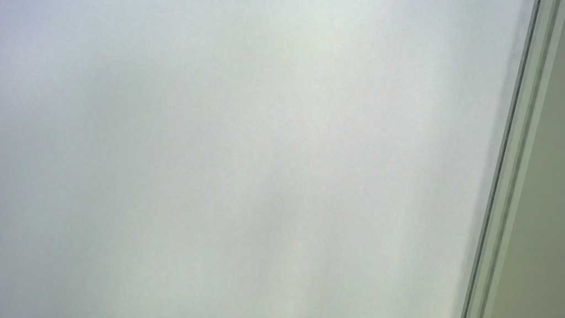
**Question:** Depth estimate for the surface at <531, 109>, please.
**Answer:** Roughly 2.00 m from the viewpoint.

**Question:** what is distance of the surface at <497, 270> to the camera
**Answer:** I'd say 2.15 m.

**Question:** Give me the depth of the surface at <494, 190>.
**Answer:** It's roughly 2.09 m from the lens.

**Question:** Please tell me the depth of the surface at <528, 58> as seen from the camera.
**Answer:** Estimated at 1.95 m.

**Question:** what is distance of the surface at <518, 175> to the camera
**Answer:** The surface at <518, 175> sits about 2.05 m away.

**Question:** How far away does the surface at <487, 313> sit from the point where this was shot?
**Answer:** Its depth is about 2.20 m.

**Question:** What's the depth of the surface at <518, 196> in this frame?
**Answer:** Looks like 2.08 m.

